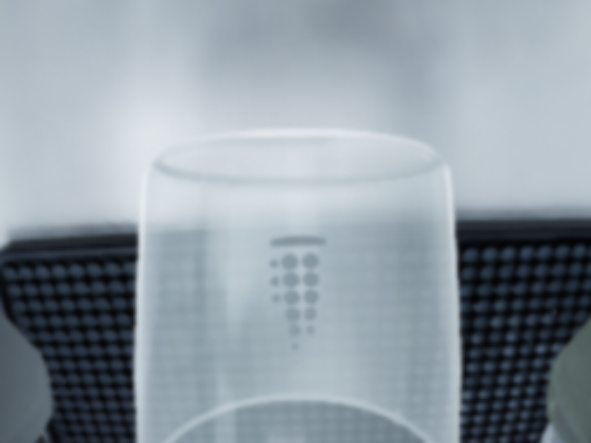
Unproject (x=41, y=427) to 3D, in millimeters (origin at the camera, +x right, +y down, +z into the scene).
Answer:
(-43, 34, 89)

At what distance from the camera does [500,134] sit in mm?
170

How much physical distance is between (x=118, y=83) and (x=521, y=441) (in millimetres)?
197

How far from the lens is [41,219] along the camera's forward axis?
0.596ft

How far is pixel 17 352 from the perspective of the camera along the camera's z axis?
8.3 cm

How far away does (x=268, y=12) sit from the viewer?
0.513 ft

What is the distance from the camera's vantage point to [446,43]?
0.159 meters

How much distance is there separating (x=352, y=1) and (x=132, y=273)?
10.4cm

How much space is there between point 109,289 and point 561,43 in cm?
16.0

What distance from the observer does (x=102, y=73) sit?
0.534 feet

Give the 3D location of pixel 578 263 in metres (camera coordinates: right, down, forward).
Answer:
(0.092, 0.012, 0.178)

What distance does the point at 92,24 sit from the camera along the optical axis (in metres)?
0.157

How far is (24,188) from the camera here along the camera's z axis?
0.177 meters

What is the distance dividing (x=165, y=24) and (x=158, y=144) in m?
0.036
